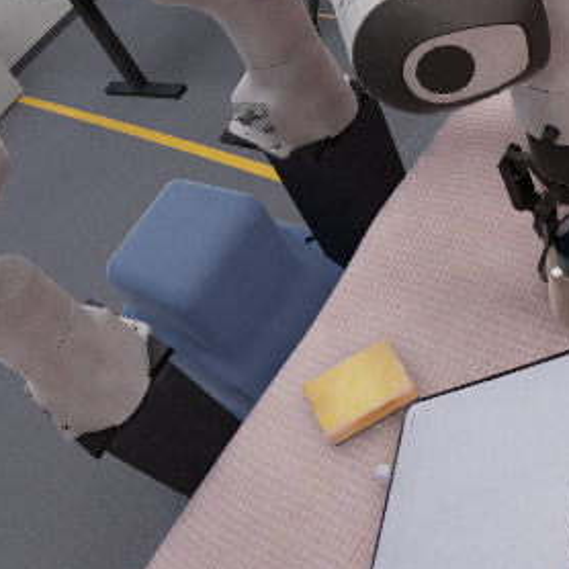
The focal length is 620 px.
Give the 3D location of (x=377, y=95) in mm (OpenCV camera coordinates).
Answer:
(51, -108, 339)

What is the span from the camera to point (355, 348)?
672 millimetres

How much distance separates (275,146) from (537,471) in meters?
0.661

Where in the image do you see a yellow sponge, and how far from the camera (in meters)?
(361, 408), 0.595 meters

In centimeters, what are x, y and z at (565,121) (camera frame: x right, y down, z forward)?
(17.5, -10.5, 35.3)

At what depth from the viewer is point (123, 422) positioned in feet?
2.464

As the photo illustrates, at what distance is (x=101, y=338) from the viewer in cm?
71.4

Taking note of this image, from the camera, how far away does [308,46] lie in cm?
79.7

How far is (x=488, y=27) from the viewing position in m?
0.286

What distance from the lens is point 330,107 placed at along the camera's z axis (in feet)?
2.834

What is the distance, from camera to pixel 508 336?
0.603 m

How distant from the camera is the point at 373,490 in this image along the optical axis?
0.571 meters

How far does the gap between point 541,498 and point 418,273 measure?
367 millimetres
